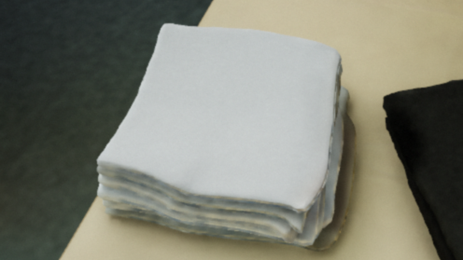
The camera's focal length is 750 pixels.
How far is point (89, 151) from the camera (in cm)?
158.7
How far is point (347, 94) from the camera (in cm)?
62.3
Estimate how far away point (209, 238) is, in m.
0.55
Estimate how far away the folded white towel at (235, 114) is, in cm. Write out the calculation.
True span ≈ 14.9 cm
Edges: (134, 100), (333, 129)
Span in pixels = sqrt((333 - 134)^2 + (129 - 100)^2) = 201 px
Depth = focal length * true span / span in pixels = 750 * 14.9 / 201 = 55.6 cm
